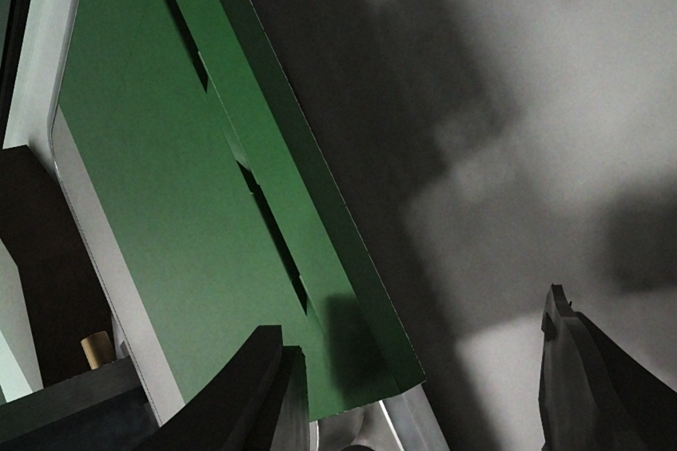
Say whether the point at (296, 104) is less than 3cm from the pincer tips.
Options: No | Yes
No
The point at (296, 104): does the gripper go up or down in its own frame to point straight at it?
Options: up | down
up
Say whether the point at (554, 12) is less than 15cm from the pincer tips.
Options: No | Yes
Yes
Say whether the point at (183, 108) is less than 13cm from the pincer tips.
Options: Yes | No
Yes
